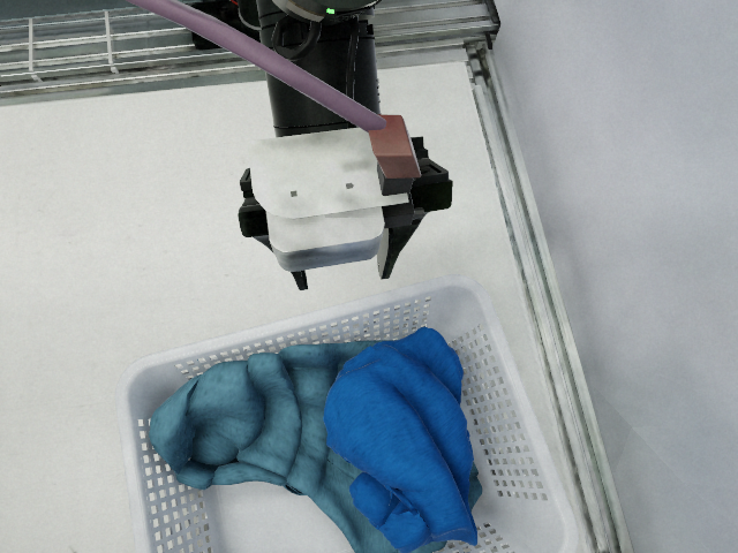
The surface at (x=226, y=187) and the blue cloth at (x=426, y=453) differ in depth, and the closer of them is the blue cloth at (x=426, y=453).
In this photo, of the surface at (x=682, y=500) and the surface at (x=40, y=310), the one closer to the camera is the surface at (x=682, y=500).
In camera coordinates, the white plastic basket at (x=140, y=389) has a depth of 45.5 centimetres.
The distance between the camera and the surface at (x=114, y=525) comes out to 50.2 centimetres.
